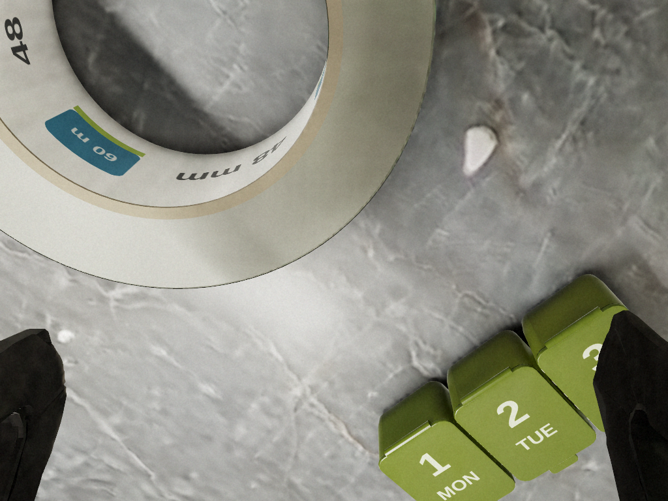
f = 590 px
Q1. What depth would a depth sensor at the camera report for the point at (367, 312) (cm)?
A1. 19.3 centimeters

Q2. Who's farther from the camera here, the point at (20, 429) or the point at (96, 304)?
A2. the point at (96, 304)

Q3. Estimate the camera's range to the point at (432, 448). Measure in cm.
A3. 18.6 centimeters

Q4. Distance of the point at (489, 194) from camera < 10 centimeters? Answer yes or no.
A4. no

